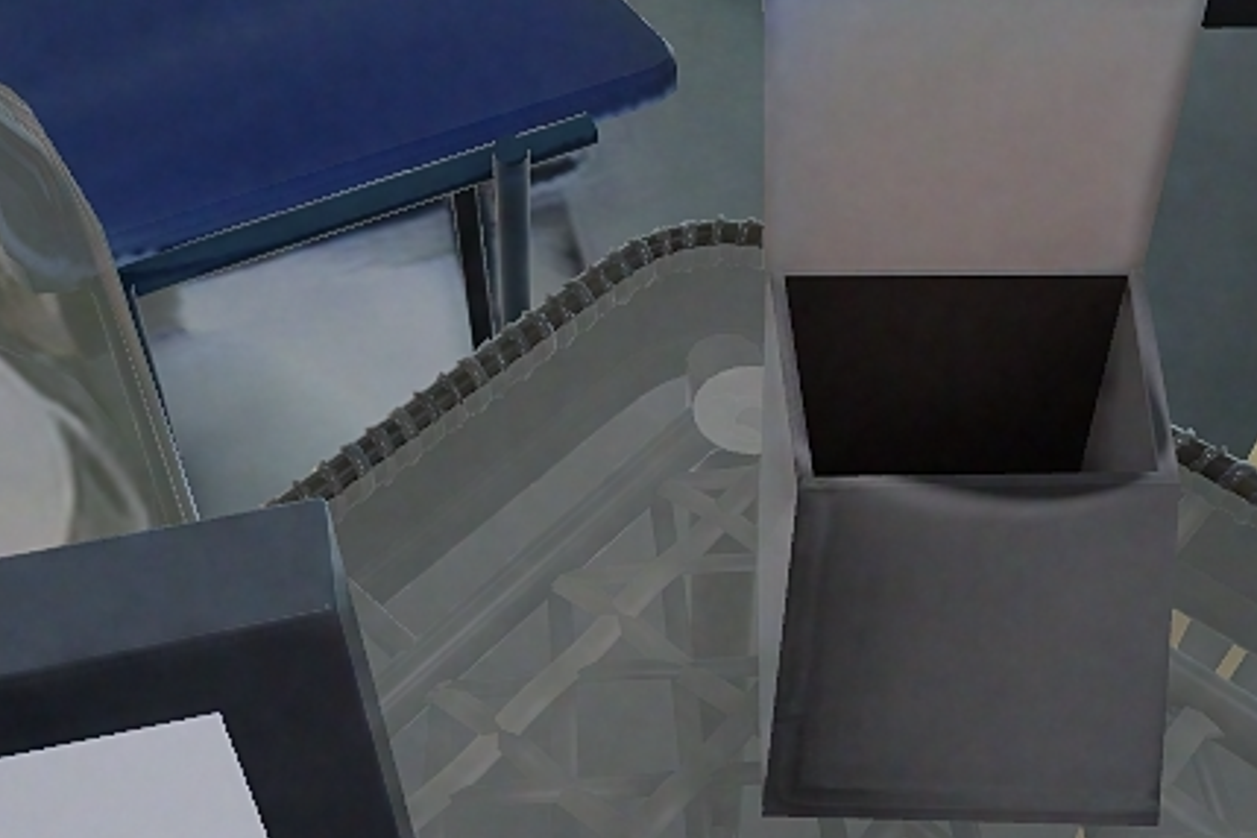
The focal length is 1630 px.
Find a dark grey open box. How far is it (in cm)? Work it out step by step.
Location: (909, 300)
Edge pixels: (761, 398), (1165, 405)
Size in the image = sqrt((1165 - 761)**2 + (405 - 398)**2) = 404 px
True size ~ 7.9 cm
Distance from the camera = focal length * true size / size in the image = 1630 * 7.9 / 404 = 31.9 cm
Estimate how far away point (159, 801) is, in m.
0.163
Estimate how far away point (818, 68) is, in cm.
30.3
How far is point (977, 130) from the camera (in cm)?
31.1
